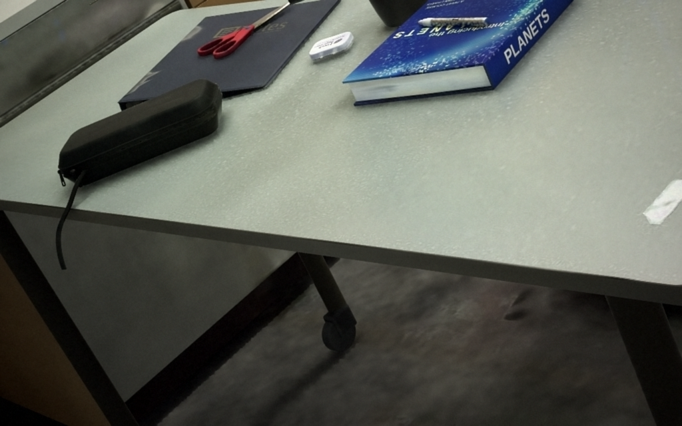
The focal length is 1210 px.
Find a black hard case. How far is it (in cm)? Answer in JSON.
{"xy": [90, 142], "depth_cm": 162.8}
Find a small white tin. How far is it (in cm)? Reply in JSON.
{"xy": [330, 48], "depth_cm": 168.1}
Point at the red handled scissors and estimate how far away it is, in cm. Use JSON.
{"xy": [245, 33], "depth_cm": 187.0}
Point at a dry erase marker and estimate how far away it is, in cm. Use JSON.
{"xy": [455, 21], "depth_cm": 147.0}
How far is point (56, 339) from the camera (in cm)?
208.2
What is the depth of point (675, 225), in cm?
96.9
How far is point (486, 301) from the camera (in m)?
2.44
